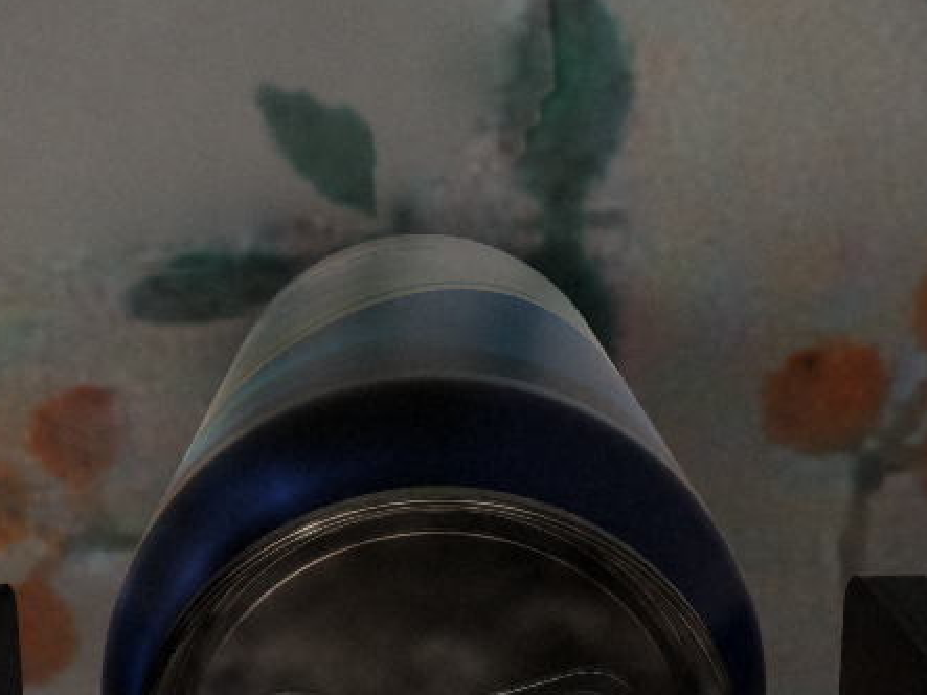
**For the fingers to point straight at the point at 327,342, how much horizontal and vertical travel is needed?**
0.011 meters left / 0.031 meters up

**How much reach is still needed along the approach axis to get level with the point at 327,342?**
Roughly 0.010 meters

